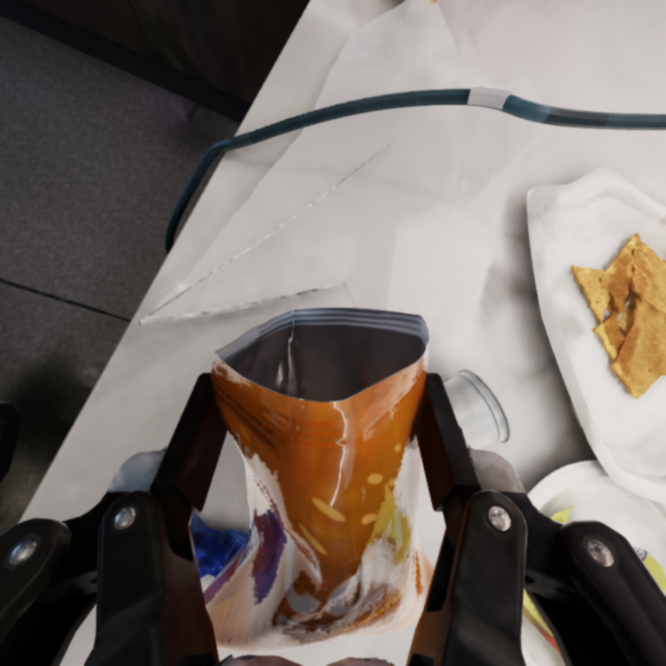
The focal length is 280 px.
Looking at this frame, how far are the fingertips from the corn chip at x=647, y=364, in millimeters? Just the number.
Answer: 265
